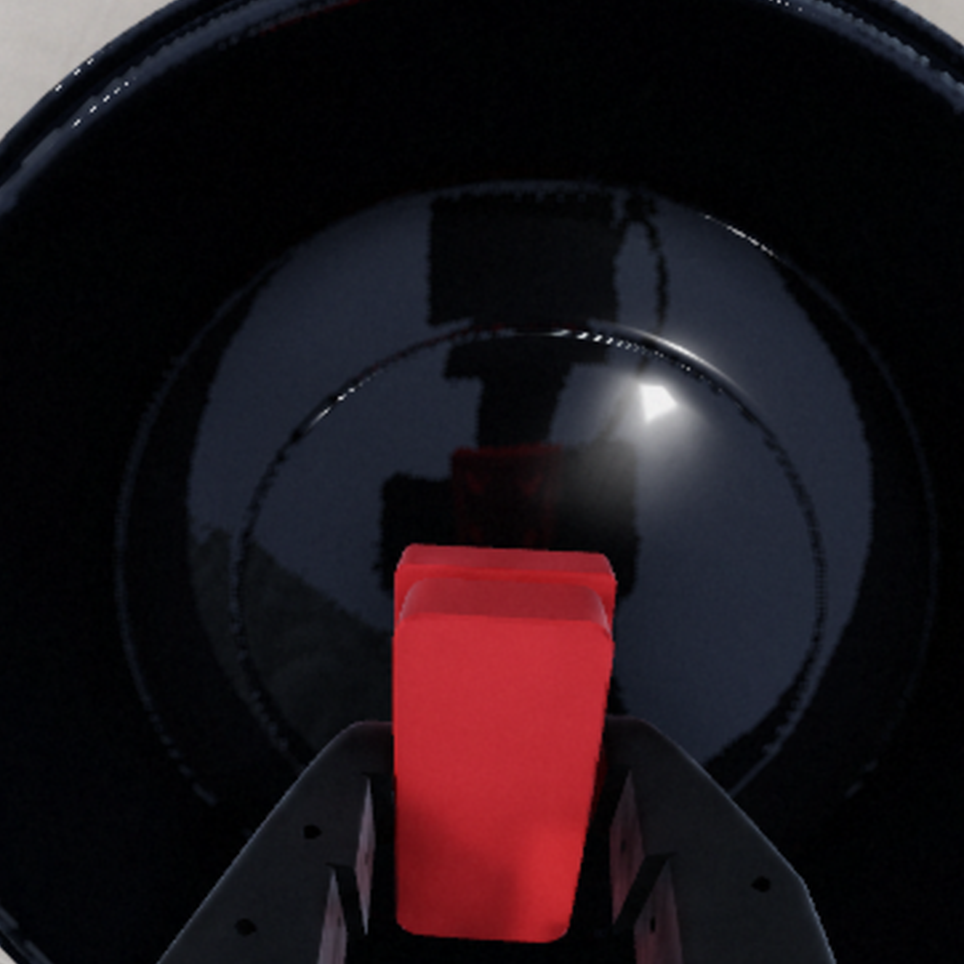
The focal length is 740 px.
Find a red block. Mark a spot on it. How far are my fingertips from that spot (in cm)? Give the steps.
Where the fingertips would meet: at (559, 730), depth ≈ 7.2 cm
Red block: at (520, 749), depth ≈ 5.9 cm
Ahead = object depth − fingertip depth = 5.9 − 7.2 = -1.3 cm
Right of the fingertips ≈ -0.5 cm
Down from the fingertips ≈ -0.2 cm
Distance = √(ahead² + right² + down²) = √((-1.3)² + (-0.5)² + (-0.2)²) = 1.4 cm
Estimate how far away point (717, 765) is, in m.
0.100
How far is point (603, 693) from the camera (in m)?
0.057
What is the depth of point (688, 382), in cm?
8.4
